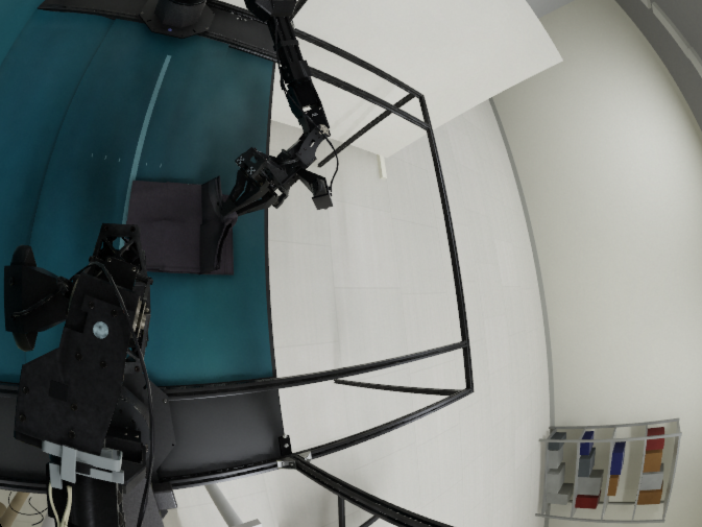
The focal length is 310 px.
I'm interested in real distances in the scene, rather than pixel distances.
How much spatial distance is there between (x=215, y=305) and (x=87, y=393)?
437 millimetres

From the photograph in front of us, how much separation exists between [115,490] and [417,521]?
334mm

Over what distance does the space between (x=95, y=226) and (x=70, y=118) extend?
0.816ft

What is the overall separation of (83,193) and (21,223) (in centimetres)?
14.0

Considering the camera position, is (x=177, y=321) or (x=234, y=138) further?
(x=234, y=138)

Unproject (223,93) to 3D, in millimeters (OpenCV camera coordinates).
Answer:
(-312, -406, 635)

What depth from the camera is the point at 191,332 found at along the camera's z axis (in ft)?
1.66

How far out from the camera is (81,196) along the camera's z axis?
412 millimetres

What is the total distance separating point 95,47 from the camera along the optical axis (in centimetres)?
42.7

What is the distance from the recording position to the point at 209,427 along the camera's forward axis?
47.9 centimetres

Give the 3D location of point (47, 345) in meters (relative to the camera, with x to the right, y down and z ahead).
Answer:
(-0.504, 0.137, 0.331)

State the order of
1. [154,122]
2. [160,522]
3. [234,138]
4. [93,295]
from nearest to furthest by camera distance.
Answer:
[93,295] → [160,522] → [154,122] → [234,138]

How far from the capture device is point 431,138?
1.13m

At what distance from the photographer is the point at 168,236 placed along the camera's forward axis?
1.604 feet

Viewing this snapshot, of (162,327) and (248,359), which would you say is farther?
(248,359)

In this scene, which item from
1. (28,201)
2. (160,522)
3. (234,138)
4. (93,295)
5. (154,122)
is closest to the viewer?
(93,295)

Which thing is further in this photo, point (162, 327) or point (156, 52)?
point (156, 52)

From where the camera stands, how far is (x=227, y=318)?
0.56m

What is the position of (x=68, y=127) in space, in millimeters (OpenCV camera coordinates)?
(-562, -260, 396)

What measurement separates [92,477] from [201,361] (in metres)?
0.43

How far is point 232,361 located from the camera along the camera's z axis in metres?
0.54

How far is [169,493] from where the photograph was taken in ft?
1.15

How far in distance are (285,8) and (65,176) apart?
504 millimetres
